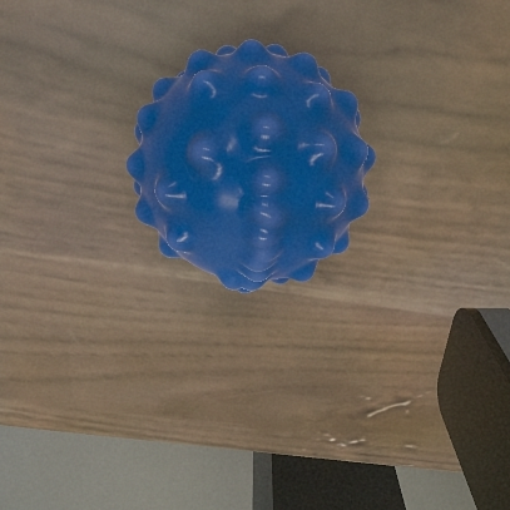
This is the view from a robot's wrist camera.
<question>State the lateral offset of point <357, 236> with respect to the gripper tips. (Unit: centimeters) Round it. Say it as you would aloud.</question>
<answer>right four centimetres</answer>
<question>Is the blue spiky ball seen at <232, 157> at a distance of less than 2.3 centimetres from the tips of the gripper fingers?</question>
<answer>no</answer>
